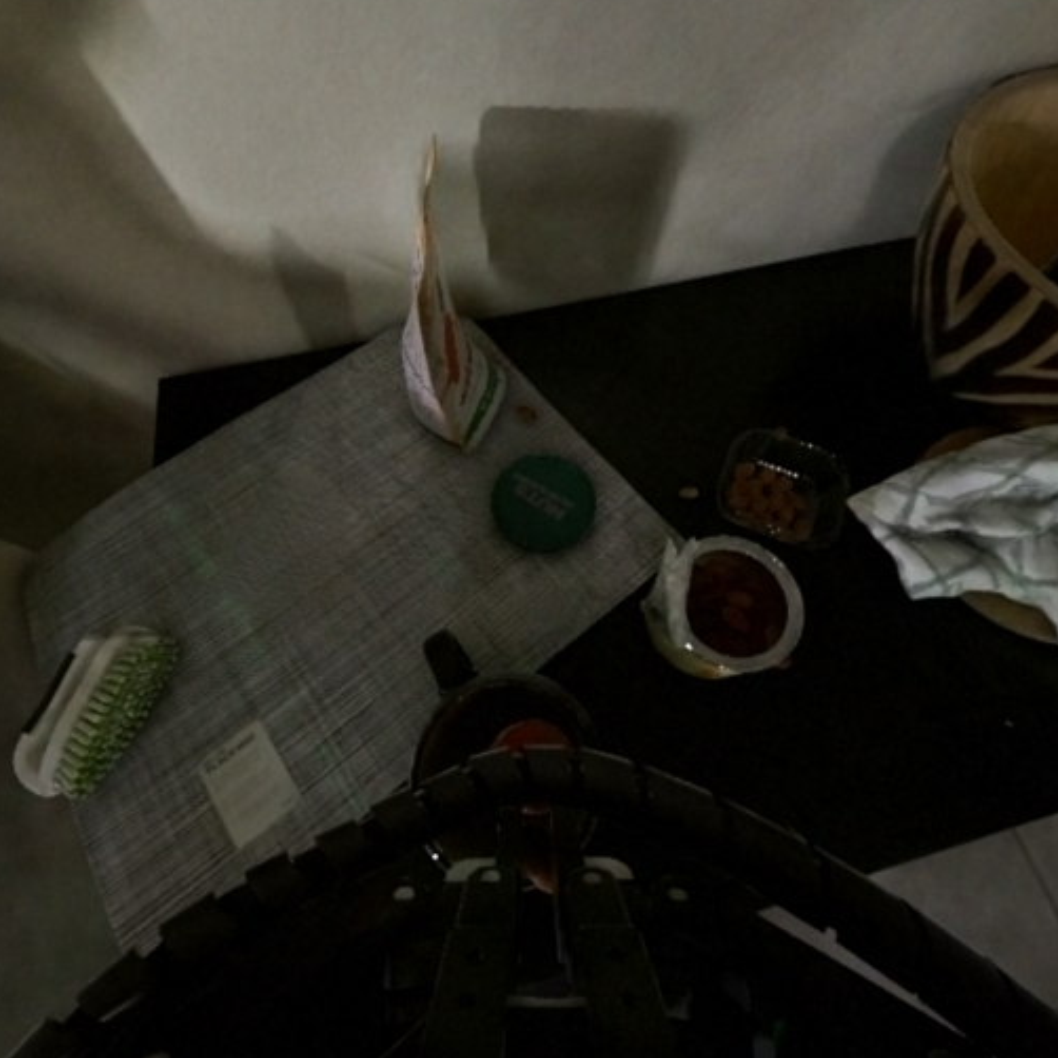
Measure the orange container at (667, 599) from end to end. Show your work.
True size ≈ 10.1 cm
Edge pixels: (640, 606), (802, 606)
Size in pixels = 802 - 640 = 162 px
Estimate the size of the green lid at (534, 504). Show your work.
True size ≈ 8.4 cm
Edge pixels: (491, 504), (596, 504)
Size in pixels = 596 - 491 = 105 px
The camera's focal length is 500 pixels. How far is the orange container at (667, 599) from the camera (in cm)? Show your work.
Distance from the camera = focal length * true size / size in pixels = 500 * 10.1 / 162 = 31.2 cm
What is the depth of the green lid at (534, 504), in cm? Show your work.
Distance from the camera = focal length * true size / size in pixels = 500 * 8.4 / 105 = 40.0 cm
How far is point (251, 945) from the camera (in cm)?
29.7
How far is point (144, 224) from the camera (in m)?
0.352
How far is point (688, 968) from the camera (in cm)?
10.3
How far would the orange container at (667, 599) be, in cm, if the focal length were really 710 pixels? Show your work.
Distance from the camera = focal length * true size / size in pixels = 710 * 10.1 / 162 = 44.3 cm
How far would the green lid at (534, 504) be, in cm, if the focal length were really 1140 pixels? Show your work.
Distance from the camera = focal length * true size / size in pixels = 1140 * 8.4 / 105 = 91.2 cm
